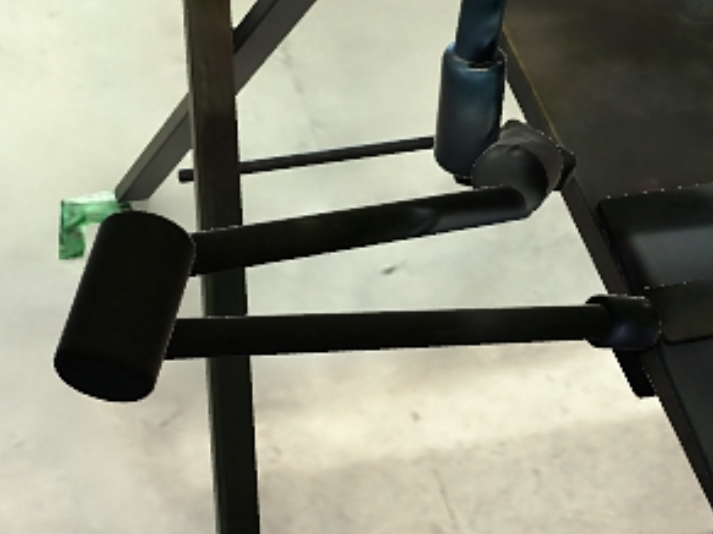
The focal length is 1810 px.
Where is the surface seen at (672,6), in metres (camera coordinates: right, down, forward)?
(0.154, -0.127, 0.873)

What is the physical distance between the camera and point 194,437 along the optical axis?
1.53 meters

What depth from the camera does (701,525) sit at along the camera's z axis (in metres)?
1.56

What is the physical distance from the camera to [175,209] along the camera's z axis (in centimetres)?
167.2

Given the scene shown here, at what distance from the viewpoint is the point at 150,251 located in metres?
0.60

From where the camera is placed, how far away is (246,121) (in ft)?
5.75

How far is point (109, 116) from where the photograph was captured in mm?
1727

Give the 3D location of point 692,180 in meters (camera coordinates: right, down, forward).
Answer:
(0.149, -0.039, 0.800)

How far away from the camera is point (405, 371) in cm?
160.6

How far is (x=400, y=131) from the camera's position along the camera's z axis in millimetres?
1781

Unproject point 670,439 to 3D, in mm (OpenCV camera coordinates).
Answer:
(279, 154, 1609)

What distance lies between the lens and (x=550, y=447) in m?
1.58
